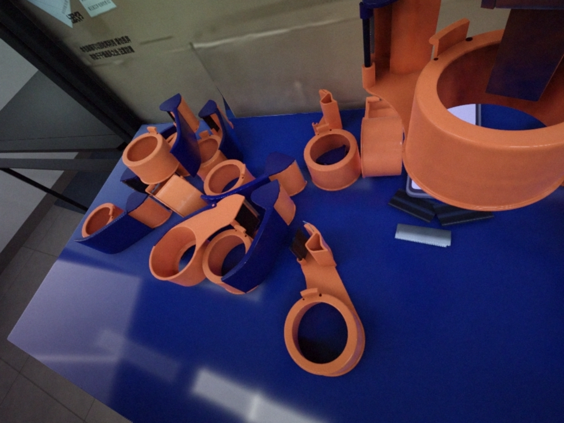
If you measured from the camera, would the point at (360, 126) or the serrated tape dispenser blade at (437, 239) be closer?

The serrated tape dispenser blade at (437, 239)

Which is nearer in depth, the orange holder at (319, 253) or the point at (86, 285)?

The orange holder at (319, 253)

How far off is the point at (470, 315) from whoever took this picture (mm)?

268mm

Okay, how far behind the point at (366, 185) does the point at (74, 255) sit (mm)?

155mm

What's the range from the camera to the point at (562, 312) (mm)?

245mm

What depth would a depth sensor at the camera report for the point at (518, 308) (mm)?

257mm

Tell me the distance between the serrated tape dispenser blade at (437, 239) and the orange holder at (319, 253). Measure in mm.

138mm

